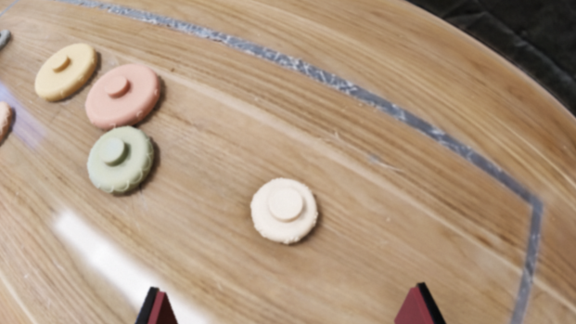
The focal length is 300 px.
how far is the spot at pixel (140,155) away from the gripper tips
Roughly 19.4 centimetres.
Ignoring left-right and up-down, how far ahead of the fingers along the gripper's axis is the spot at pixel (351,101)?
Roughly 22.6 centimetres.
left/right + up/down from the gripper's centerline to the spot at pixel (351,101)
Right: 7.7 centimetres, then up: 2.1 centimetres.
